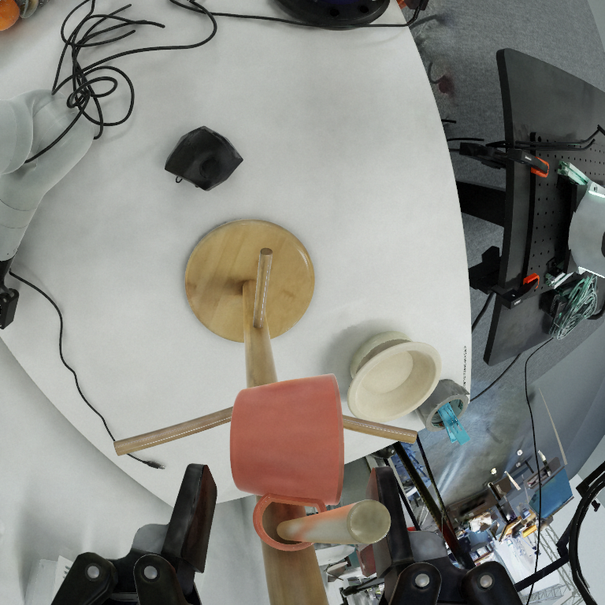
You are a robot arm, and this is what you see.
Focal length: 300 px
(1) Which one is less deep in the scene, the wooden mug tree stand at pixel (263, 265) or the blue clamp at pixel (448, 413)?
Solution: The wooden mug tree stand is nearer the lens.
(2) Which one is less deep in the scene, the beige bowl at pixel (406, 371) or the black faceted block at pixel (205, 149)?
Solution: The black faceted block is nearer the lens.
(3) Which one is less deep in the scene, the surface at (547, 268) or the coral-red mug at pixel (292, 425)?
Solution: The coral-red mug at pixel (292, 425) is nearer the lens.
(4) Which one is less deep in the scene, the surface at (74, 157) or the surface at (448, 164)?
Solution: The surface at (74, 157) is nearer the lens.
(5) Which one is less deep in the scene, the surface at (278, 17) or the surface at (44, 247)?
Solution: The surface at (278, 17) is nearer the lens.
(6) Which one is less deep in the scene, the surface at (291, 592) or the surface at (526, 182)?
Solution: The surface at (291, 592) is nearer the lens.
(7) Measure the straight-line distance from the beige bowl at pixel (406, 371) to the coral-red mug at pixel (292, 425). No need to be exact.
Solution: 41 centimeters or so.
